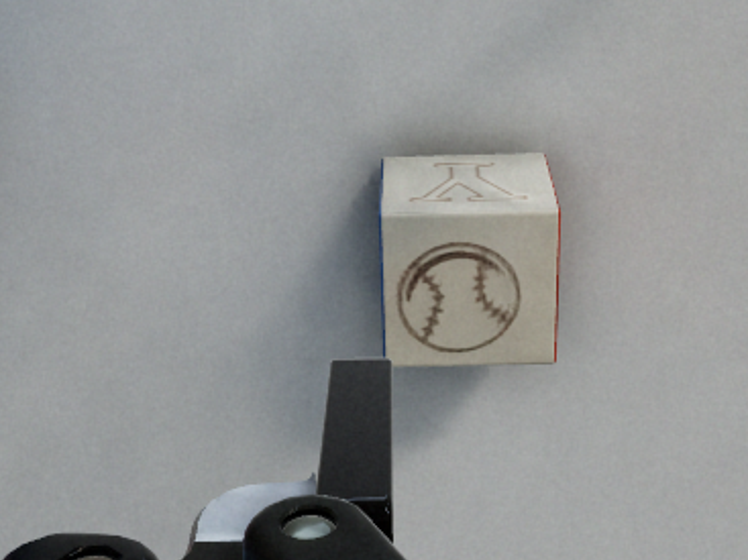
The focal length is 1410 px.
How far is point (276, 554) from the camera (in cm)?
11.8
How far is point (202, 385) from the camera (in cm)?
28.9
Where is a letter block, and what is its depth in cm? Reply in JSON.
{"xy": [498, 222], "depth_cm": 23.9}
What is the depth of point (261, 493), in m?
0.139
